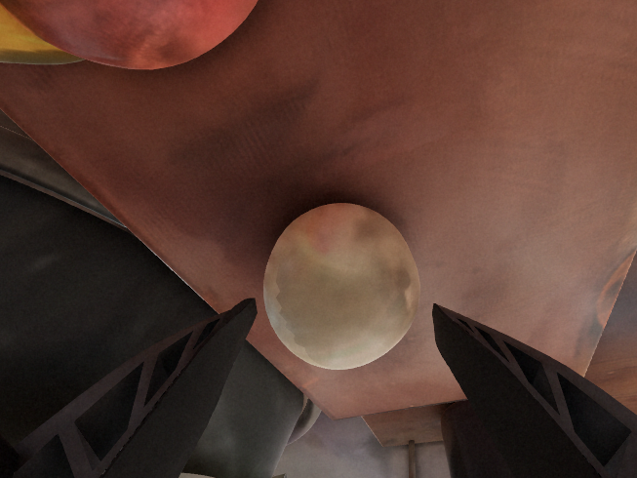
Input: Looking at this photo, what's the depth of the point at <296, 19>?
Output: 3.1in
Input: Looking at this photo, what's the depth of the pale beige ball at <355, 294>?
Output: 3.1in
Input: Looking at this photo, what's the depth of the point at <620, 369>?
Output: 8.8in
